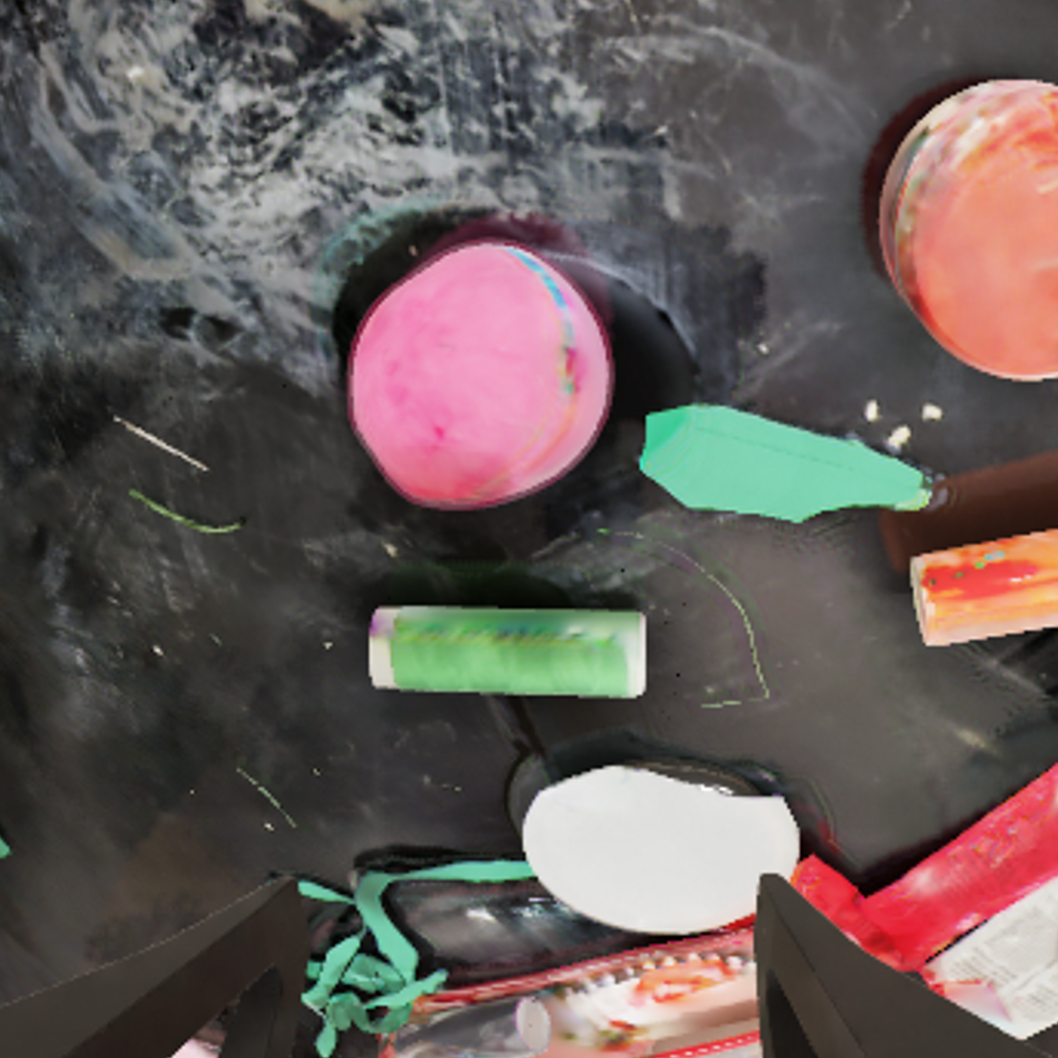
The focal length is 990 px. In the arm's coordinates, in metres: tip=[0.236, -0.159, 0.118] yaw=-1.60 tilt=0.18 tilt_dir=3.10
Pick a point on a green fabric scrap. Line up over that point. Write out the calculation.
Green fabric scrap: at (742, 469)
Where the gripper would land: (549, 677)
Offset right in the picture ~ 0.038 m
Offset up in the picture ~ 0.037 m
Picture right, in the arm's axes = (cos(yaw), sin(yaw)) = (cos(-1.60), sin(-1.60)) = (-0.029, -1.000)
Picture up, in the arm's axes = (-sin(yaw), cos(yaw)) = (1.000, -0.029)
Move = offset right * picture right + offset up * picture up = 0.038 * (-0.029, -1.000) + 0.037 * (1.000, -0.029) = (0.036, -0.039) m
New position = tip + move = (0.236, -0.159) + (0.036, -0.039) = (0.272, -0.198) m
Length of the move = sqrt(0.036**2 + (-0.039)**2) = 0.053 m
Already lined up (within 0.02 m)? 0.053 >= 0.02, so no
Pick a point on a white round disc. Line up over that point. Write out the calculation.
White round disc: at (687, 875)
Where the gripper would land: (549, 677)
Offset right in the picture ~ 0.030 m
Offset up in the picture ~ -0.071 m
Picture right, in the arm's axes = (cos(yaw), sin(yaw)) = (cos(-1.60), sin(-1.60)) = (-0.029, -1.000)
Picture up, in the arm's axes = (-sin(yaw), cos(yaw)) = (1.000, -0.029)
Move = offset right * picture right + offset up * picture up = 0.030 * (-0.029, -1.000) + (-0.071) * (1.000, -0.029) = (-0.072, -0.028) m
New position = tip + move = (0.236, -0.159) + (-0.072, -0.028) = (0.164, -0.187) m
Length of the move = sqrt((-0.072)**2 + (-0.028)**2) = 0.077 m
Already lined up (within 0.02 m)? 0.077 >= 0.02, so no
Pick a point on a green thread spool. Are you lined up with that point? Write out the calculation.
Green thread spool: at (438, 635)
Where the gripper would land: (549, 677)
Offset right in the picture ~ -0.022 m
Offset up in the picture ~ 0.007 m
Picture right, in the arm's axes = (cos(yaw), sin(yaw)) = (cos(-1.60), sin(-1.60)) = (-0.029, -1.000)
Picture up, in the arm's axes = (-sin(yaw), cos(yaw)) = (1.000, -0.029)
Move = offset right * picture right + offset up * picture up = -0.022 * (-0.029, -1.000) + 0.007 * (1.000, -0.029) = (0.008, 0.022) m
New position = tip + move = (0.236, -0.159) + (0.008, 0.022) = (0.244, -0.137) m
Length of the move = sqrt(0.008**2 + 0.022**2) = 0.023 m
Lined up (within 0.02 m)? 0.023 >= 0.02, so no
